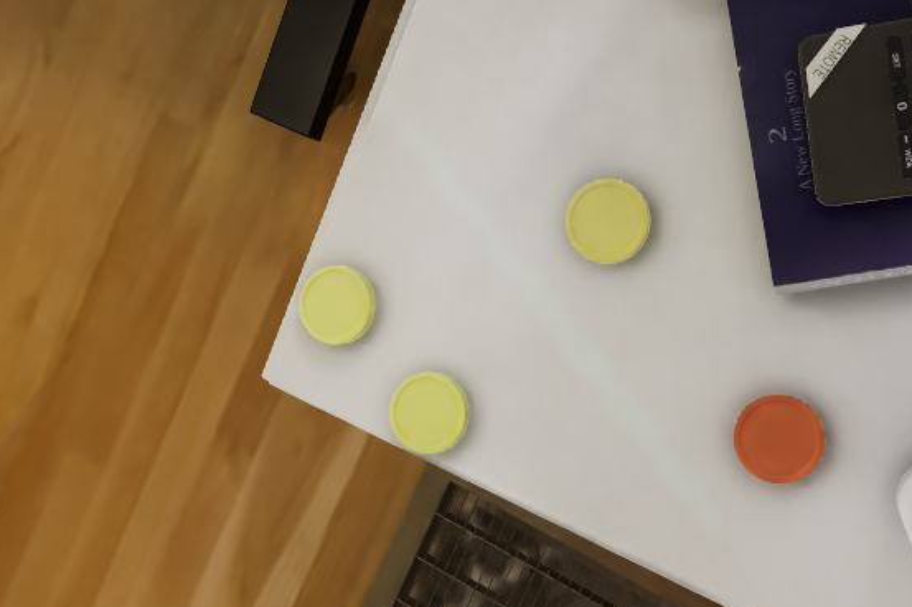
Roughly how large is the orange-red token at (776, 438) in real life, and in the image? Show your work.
Actual size ≈ 3.2 cm
Endpoints: (734, 438), (824, 438)
Size in the image = 824 - 734 = 90 px
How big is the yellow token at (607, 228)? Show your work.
Actual size ≈ 3.3 cm
Endpoints: (607, 178), (607, 263)
Size in the image = 263 - 178 = 85 px
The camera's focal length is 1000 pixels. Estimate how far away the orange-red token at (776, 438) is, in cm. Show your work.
Distance = focal length · actual size / size in the image = 1000 · 3.2 / 90 = 35.6 cm
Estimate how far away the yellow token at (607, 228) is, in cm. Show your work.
Distance = focal length · actual size / size in the image = 1000 · 3.3 / 85 = 38.8 cm
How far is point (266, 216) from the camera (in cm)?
113.0
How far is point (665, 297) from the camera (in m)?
0.386
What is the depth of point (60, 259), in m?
1.201
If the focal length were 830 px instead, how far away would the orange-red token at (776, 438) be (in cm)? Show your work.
Distance = focal length · actual size / size in the image = 830 · 3.2 / 90 = 29.5 cm
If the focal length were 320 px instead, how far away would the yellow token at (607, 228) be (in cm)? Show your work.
Distance = focal length · actual size / size in the image = 320 · 3.3 / 85 = 12.4 cm
